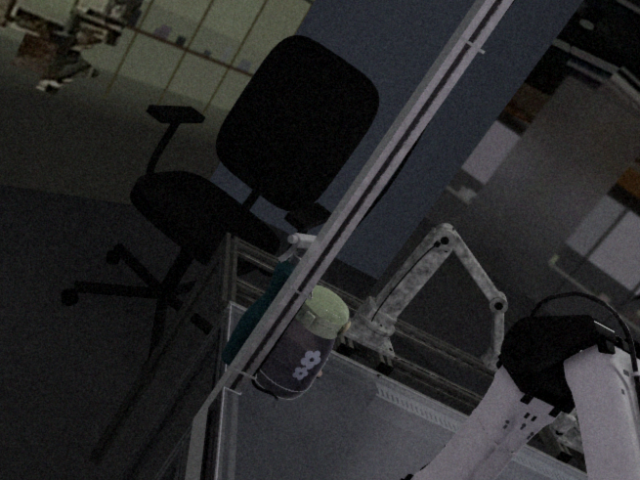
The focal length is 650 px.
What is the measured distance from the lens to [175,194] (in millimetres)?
2141

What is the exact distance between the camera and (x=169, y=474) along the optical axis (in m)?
1.057

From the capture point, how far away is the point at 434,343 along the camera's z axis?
1635 mm

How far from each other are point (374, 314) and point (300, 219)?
0.711 meters

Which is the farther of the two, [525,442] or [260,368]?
[260,368]

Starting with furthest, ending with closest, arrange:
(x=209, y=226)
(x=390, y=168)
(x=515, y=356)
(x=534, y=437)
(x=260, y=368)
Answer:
1. (x=209, y=226)
2. (x=534, y=437)
3. (x=260, y=368)
4. (x=390, y=168)
5. (x=515, y=356)

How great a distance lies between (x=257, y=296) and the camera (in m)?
1.317

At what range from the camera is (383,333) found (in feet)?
4.270

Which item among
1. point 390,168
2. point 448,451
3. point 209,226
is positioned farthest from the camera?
point 209,226

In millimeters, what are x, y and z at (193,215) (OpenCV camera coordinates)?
(-409, -79, 2086)

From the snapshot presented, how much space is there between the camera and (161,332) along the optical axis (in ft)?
6.986

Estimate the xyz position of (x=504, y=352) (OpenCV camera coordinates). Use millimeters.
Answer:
(199, 121, 719)

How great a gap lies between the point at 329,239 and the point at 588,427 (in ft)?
1.327

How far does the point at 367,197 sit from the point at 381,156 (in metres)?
0.060

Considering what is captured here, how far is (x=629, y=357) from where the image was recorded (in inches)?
24.90

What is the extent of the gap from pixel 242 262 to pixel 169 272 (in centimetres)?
38.0

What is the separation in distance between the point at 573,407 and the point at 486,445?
0.099 metres

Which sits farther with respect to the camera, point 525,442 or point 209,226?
point 209,226

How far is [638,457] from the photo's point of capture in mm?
562

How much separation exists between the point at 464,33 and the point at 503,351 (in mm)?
377

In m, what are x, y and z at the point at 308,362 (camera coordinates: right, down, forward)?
(-0.019, 0.188, 1.010)

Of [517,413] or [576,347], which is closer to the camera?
[576,347]

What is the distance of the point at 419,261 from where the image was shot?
1.262 m
